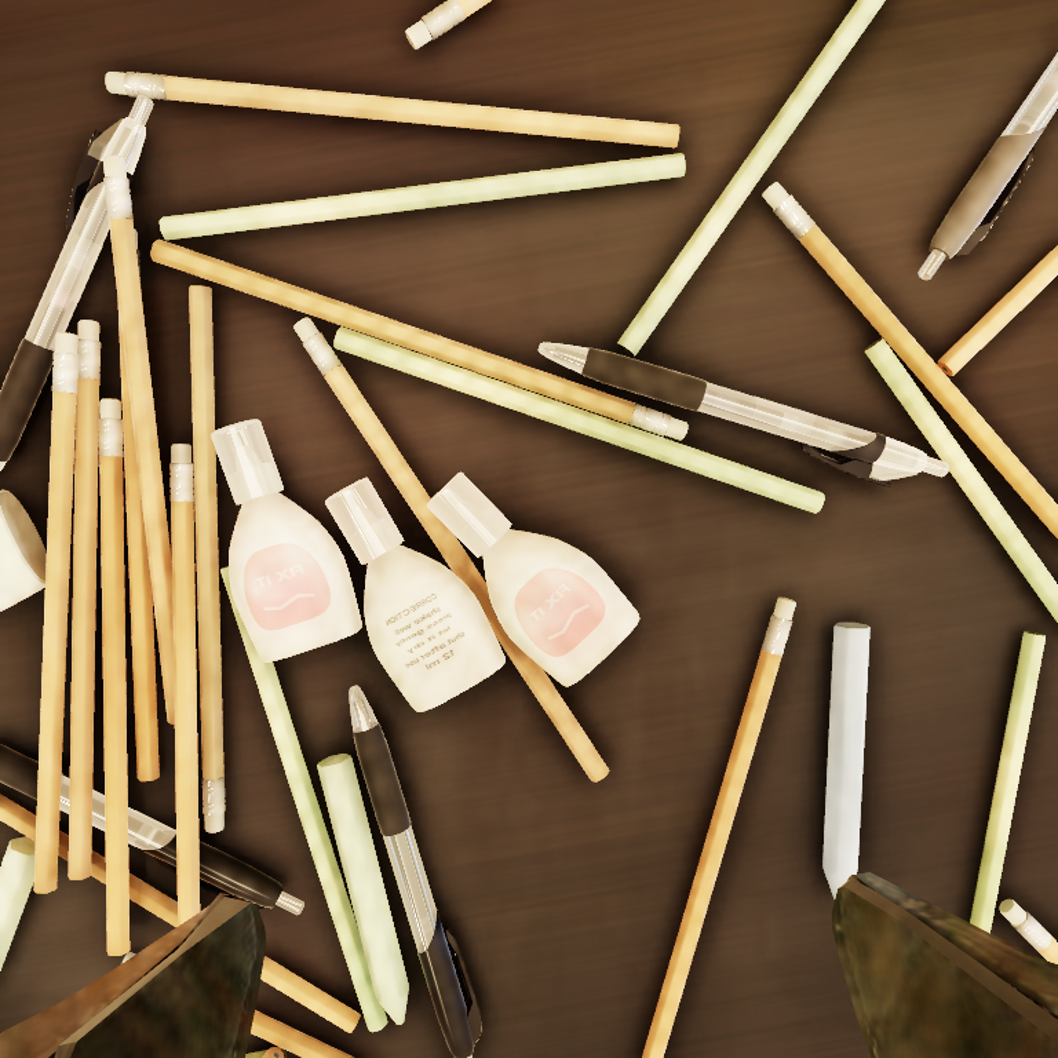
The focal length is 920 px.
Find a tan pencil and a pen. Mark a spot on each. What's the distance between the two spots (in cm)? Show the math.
Tan pencil: pixel (134, 349), depth ≈ 29.6 cm
Pen: pixel (466, 1014), depth ≈ 32.5 cm
Difference across the image ≈ 25.3 cm
Depth difference = 32.5 − 29.6 = 2.9 cm
Distance = √(difference across the image² + depth difference²) = √(25.3² + 2.9²) = 25.5 cm
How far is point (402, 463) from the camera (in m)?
0.309
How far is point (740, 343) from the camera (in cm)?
31.3
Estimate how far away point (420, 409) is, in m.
0.313
